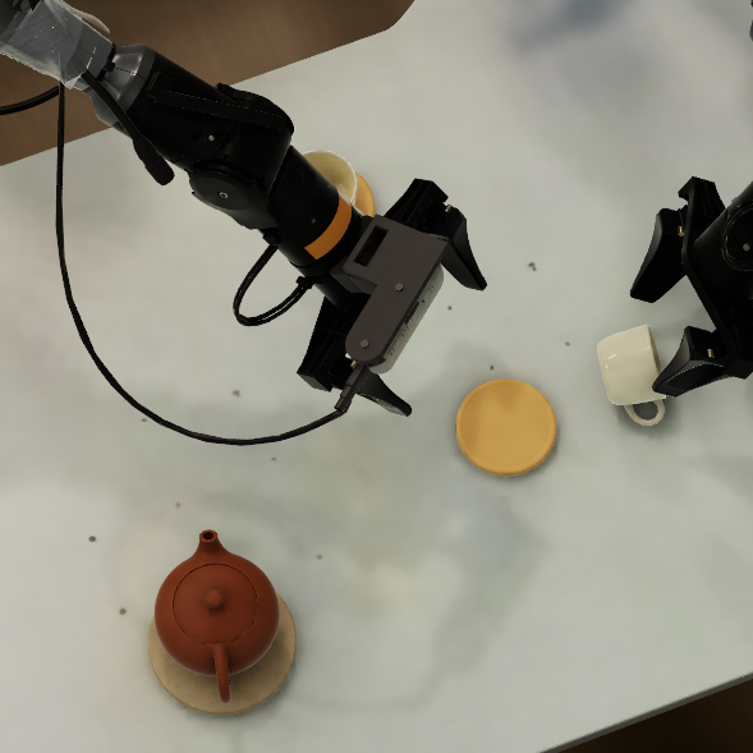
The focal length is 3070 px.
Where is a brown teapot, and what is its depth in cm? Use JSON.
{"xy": [238, 655], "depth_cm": 213.6}
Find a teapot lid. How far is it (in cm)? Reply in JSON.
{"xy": [216, 591], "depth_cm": 212.4}
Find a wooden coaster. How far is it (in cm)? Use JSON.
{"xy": [505, 417], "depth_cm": 224.1}
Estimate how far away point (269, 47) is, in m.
3.163
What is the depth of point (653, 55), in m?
2.333
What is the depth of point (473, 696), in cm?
218.6
